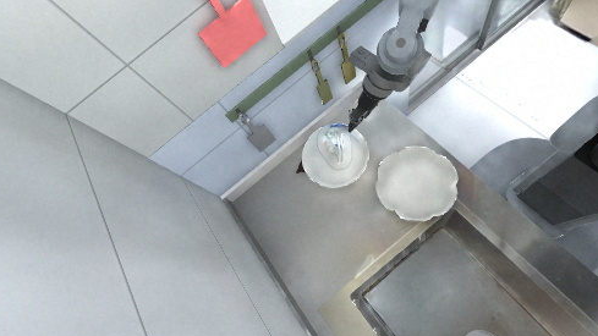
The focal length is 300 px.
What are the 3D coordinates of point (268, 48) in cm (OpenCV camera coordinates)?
(-6.5, -25.7, 64.7)

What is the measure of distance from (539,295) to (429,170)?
0.376 meters

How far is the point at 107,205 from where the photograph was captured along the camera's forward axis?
0.423 metres

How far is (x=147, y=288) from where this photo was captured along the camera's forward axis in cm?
37.5

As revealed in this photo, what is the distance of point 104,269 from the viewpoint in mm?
339

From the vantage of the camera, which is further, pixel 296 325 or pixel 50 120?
pixel 296 325

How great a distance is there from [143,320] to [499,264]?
2.725 ft

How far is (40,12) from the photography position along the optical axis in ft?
1.293

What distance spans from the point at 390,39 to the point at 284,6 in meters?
0.274

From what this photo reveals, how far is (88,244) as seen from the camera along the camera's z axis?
1.128ft

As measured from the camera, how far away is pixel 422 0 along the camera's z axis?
1.841 ft

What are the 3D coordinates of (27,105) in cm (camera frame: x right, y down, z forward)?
(-38.1, -8.8, 42.9)

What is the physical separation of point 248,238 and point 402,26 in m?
0.653

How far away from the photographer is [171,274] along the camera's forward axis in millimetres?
440

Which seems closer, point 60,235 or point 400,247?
point 60,235

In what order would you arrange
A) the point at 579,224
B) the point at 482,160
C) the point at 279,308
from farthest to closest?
the point at 482,160
the point at 579,224
the point at 279,308

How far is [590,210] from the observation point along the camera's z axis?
0.818m
